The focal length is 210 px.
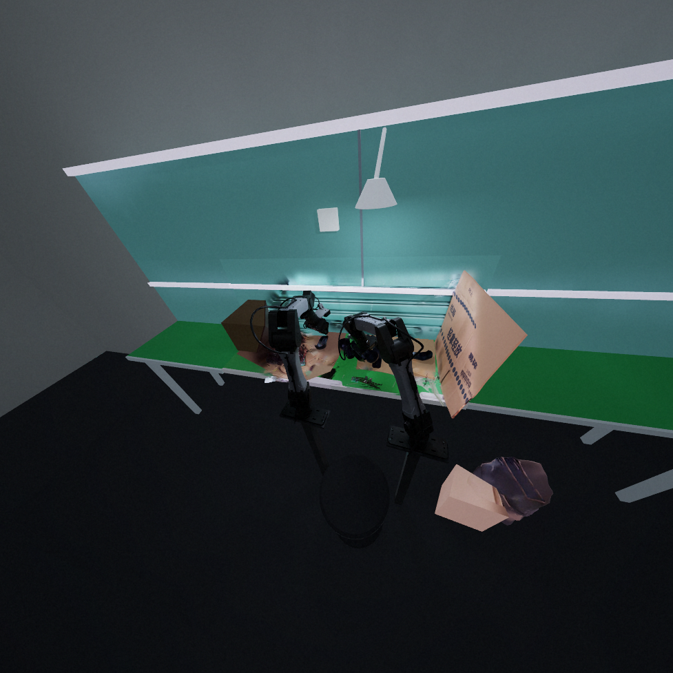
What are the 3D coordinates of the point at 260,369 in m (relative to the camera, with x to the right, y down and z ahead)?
(-0.419, 0.183, 1.131)

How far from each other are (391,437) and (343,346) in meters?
0.570

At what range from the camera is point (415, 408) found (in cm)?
65.2

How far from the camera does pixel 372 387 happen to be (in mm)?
952

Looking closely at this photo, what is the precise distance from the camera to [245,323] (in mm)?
1109

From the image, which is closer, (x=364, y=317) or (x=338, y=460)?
(x=364, y=317)

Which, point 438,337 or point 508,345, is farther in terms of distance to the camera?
point 438,337

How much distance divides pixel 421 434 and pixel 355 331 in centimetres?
44.9

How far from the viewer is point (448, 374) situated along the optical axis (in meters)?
0.875

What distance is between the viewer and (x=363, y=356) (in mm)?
1108

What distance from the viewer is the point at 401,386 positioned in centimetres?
65.8

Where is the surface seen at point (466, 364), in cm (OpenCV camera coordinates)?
(49.5, 10.6, 76.9)

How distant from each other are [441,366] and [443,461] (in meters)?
0.414

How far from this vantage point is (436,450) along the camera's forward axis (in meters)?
0.706

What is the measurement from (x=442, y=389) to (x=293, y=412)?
0.662 meters

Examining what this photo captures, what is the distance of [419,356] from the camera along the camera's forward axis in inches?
42.42

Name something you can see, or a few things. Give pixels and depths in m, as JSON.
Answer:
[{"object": "carton", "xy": [471, 505], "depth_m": 0.910}, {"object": "large cardboard box", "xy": [475, 329], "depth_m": 0.733}, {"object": "stool", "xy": [347, 507], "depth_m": 0.869}, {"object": "green work mat", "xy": [388, 383], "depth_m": 0.967}]

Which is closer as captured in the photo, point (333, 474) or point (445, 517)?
point (333, 474)
